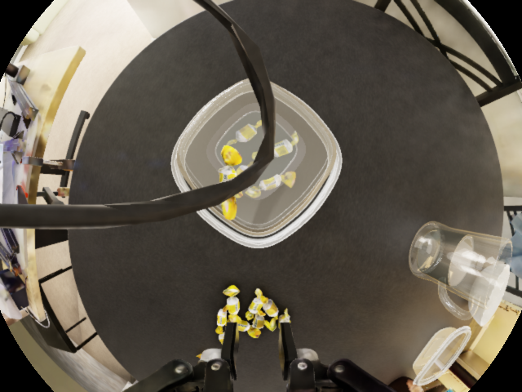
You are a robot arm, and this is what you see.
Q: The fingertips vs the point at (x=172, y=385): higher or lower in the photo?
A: In the photo, the fingertips appear higher than the point at (x=172, y=385).
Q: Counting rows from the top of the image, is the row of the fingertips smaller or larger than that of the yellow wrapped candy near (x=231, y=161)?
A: The row number is larger for the fingertips.
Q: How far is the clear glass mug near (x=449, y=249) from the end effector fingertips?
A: The Euclidean distance from the gripper fingertips to the clear glass mug near (x=449, y=249) is 24.7cm.
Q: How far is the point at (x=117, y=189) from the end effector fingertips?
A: The Euclidean distance from the gripper fingertips to the point at (x=117, y=189) is 25.4cm.
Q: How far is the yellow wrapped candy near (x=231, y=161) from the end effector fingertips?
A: The Euclidean distance from the gripper fingertips to the yellow wrapped candy near (x=231, y=161) is 13.4cm.
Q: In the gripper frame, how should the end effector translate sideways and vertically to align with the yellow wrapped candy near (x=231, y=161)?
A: The sideways and vertical offset from the gripper's axis to the yellow wrapped candy near (x=231, y=161) is 2.3cm to the left and 12.5cm up.
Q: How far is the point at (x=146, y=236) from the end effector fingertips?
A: The Euclidean distance from the gripper fingertips to the point at (x=146, y=236) is 19.5cm.
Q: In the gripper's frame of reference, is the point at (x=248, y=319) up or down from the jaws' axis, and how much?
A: In the gripper's frame, the vertical correction needed to align with the point at (x=248, y=319) is 6.8cm down.
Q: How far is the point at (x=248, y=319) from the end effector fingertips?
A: The Euclidean distance from the gripper fingertips to the point at (x=248, y=319) is 12.9cm.
